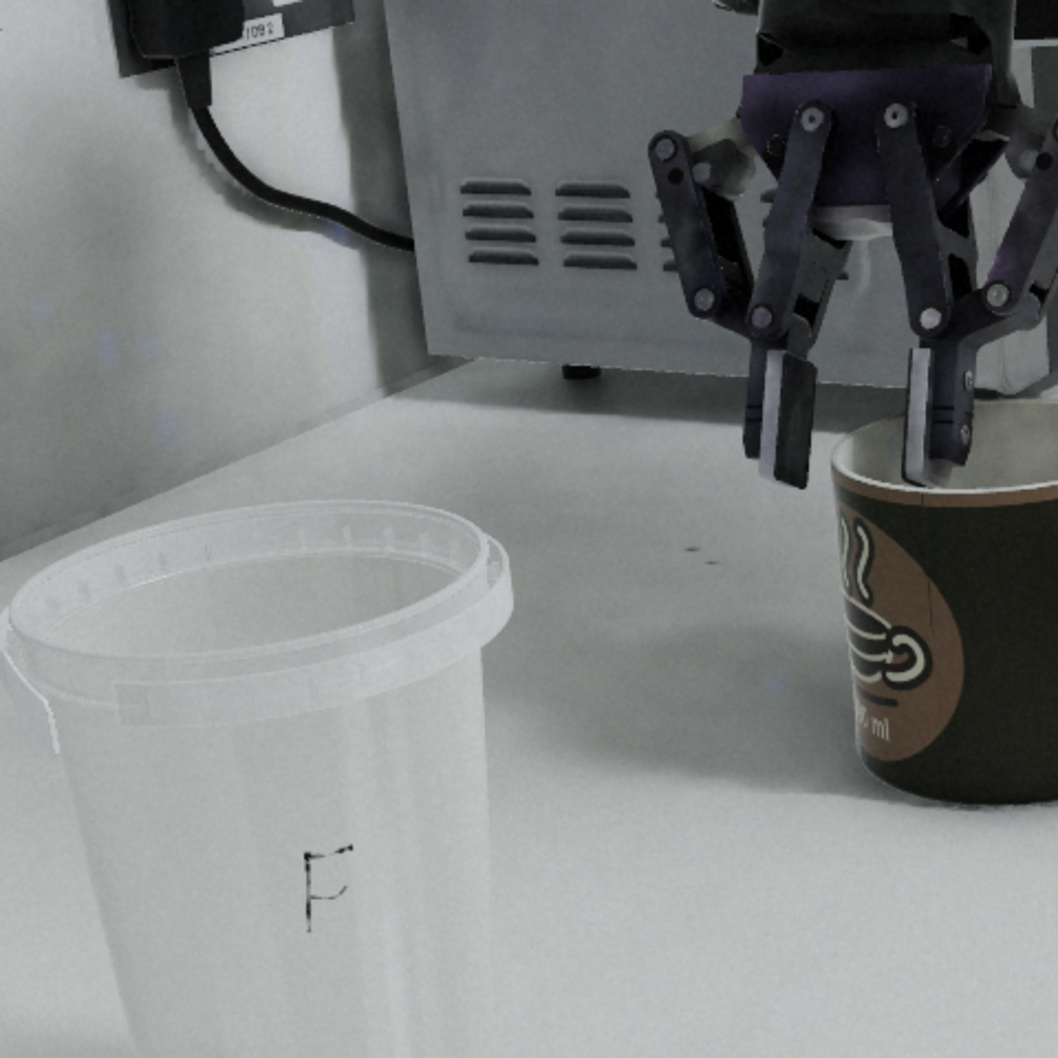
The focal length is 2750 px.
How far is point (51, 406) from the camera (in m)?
1.07
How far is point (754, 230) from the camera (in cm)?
109.5
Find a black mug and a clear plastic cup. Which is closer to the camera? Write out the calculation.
Black mug: at (1052, 510), depth ~ 71.0 cm
Clear plastic cup: at (179, 695), depth ~ 51.0 cm
Comparison: 51.0 < 71.0
Closer: clear plastic cup
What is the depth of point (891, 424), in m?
0.78
